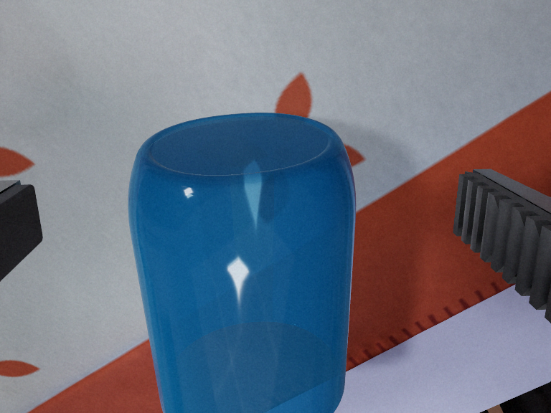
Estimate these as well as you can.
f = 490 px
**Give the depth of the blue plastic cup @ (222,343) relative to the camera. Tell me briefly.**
Roughly 0.142 m from the viewpoint.

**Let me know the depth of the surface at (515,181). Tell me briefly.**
I'd estimate 0.088 m.

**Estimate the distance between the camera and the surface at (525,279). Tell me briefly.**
0.073 m, roughly.

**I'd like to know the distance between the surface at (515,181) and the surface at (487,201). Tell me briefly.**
About 0.009 m.

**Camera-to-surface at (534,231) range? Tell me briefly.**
It's roughly 0.070 m from the lens.

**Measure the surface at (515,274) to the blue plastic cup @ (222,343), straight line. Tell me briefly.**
About 0.089 m apart.

